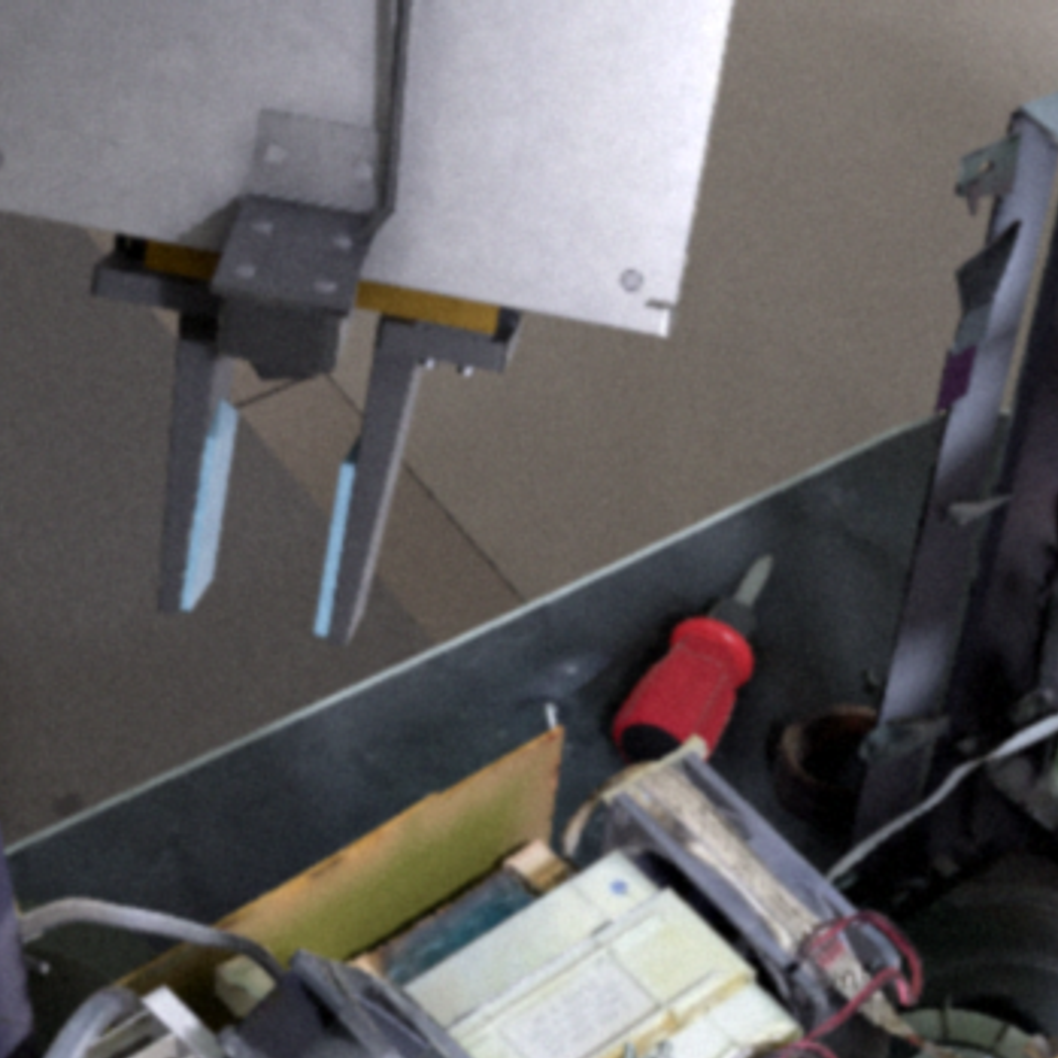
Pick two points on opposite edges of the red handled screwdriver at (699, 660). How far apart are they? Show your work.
Actual span ≈ 2.7 cm
Edges: (670, 640), (739, 687)
Span in the image = √((739 - 670)² + (687 - 640)²) = 83 px
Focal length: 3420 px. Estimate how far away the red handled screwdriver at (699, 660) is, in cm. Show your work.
Distance = focal length × actual span / span in the image = 3420 × 2.7 / 83 = 111.3 cm
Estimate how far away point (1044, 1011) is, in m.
0.894
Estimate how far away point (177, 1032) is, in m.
0.648
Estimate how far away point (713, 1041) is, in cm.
72.4
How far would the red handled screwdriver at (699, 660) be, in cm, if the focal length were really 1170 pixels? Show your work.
Distance = focal length × actual span / span in the image = 1170 × 2.7 / 83 = 38.1 cm
